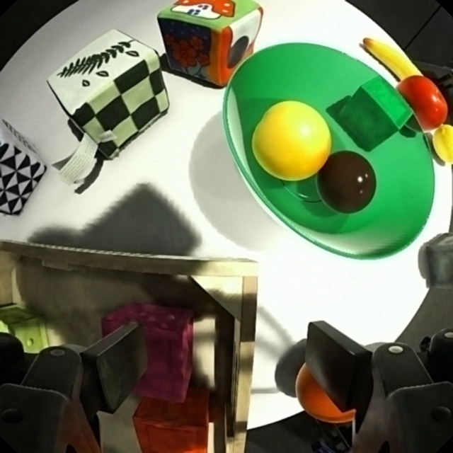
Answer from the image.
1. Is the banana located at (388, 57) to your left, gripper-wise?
no
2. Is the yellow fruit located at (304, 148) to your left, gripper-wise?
no
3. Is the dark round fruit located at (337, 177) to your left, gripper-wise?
no
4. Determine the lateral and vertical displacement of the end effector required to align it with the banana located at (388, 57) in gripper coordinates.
The gripper should go 25.7 cm right and 33.0 cm up.
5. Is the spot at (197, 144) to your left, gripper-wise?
yes
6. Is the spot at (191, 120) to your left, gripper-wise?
yes
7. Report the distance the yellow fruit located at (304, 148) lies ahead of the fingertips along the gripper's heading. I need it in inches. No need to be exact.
Roughly 1 inch.
